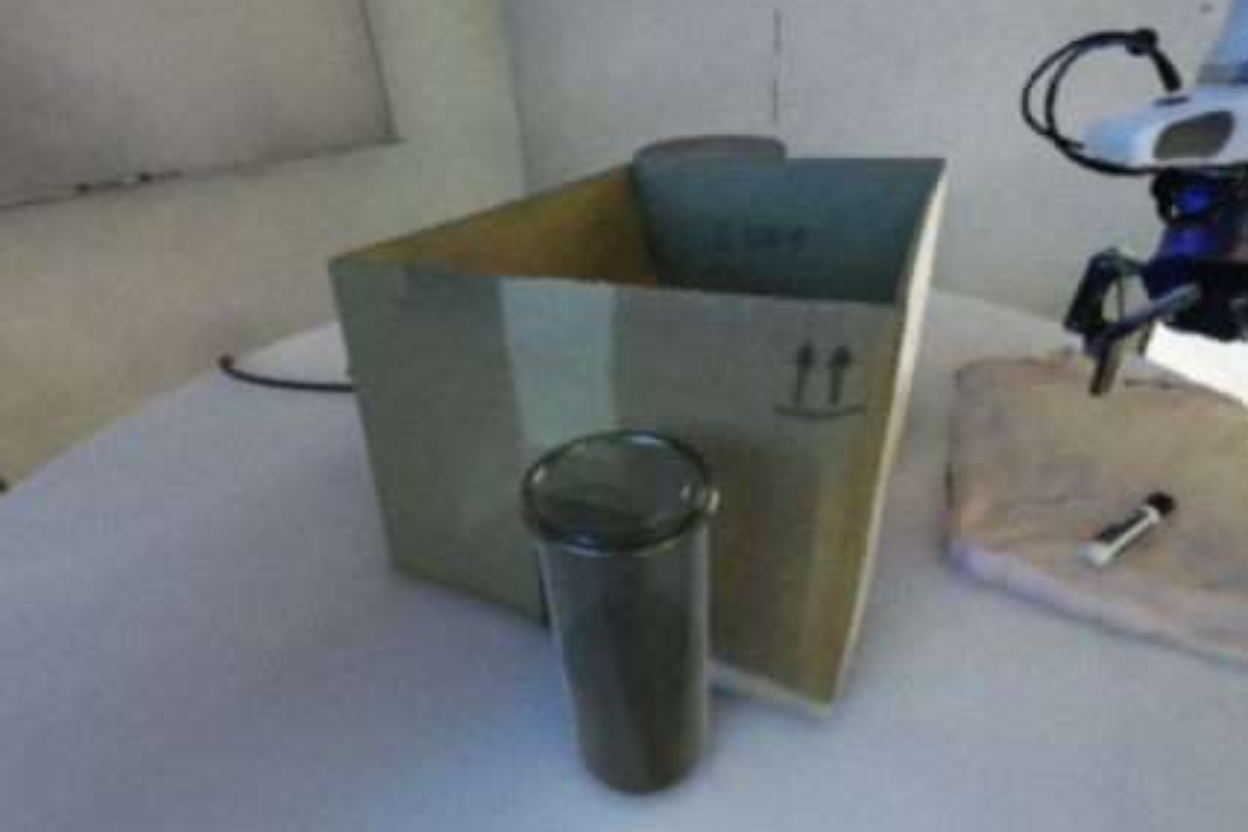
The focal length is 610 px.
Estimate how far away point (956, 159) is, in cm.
189.0
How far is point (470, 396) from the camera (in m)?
0.40
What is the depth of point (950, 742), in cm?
35.3
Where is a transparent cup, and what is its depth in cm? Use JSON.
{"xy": [648, 645], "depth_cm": 28.2}
